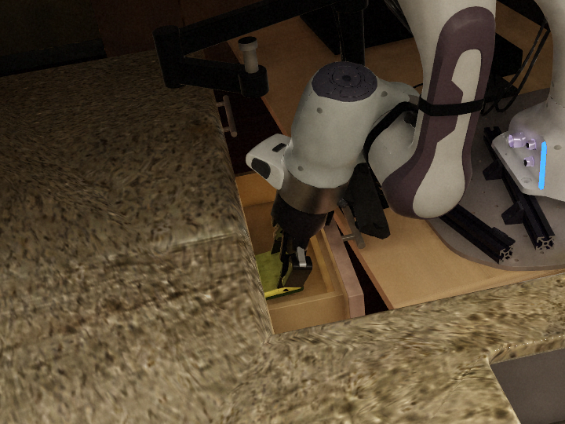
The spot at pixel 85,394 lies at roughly 28 inches from the camera.
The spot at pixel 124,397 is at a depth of 28 inches.
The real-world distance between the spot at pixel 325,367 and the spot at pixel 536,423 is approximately 11 inches.
